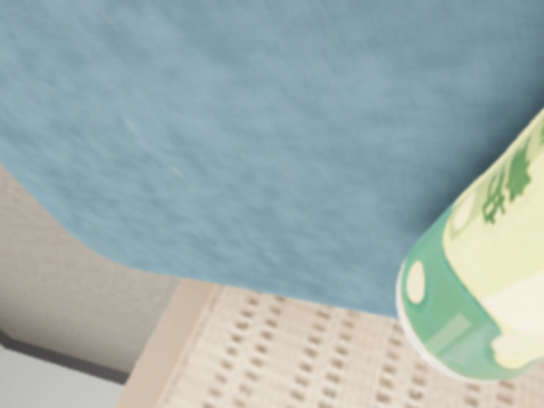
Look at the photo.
### Given pixel (x=252, y=350) and pixel (x=480, y=348), return the one farther from the camera.
Pixel (x=252, y=350)

### Camera distance of pixel (x=511, y=310)?
Approx. 0.195 m

### Pixel (x=188, y=79) — depth?
Approx. 0.270 m

### Range to pixel (x=305, y=27)?
Approx. 0.218 m

### what is distance of pixel (x=370, y=152) to the camera
Approx. 0.262 m

### What's the range from the camera to pixel (x=441, y=48)?
Approx. 0.202 m

